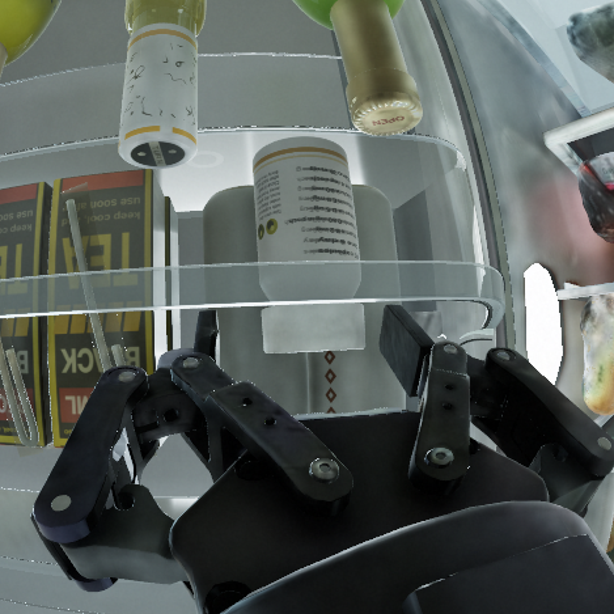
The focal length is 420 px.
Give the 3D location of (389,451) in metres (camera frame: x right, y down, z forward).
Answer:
(0.020, 0.032, 0.091)

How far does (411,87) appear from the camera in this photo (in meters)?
0.141

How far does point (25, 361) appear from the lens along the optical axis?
0.161 meters

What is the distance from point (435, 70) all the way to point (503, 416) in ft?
0.659

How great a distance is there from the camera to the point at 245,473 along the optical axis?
8.3 cm

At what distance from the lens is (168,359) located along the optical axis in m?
0.132

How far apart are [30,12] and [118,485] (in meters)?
0.206

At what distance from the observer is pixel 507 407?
0.121m

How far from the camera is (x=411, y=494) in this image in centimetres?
7.9

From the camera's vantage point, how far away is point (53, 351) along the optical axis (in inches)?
6.43

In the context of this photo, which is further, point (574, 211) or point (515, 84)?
point (574, 211)

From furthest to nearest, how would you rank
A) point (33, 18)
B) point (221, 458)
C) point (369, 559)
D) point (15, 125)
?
point (15, 125) → point (33, 18) → point (221, 458) → point (369, 559)

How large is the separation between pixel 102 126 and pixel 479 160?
0.308 m

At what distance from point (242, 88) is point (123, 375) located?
0.264 m

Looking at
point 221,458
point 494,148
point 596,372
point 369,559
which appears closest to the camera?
point 369,559

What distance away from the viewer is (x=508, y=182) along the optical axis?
1.087ft

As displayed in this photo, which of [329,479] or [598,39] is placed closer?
[329,479]

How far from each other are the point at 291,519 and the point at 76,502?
42 millimetres

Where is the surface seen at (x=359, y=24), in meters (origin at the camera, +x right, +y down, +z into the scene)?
(0.026, -0.115, 0.145)

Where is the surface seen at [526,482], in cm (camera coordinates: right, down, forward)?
(5.2, 3.8, 8.1)

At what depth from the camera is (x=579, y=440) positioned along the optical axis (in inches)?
3.54

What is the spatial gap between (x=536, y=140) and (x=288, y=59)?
30.6cm

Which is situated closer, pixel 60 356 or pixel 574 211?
pixel 60 356
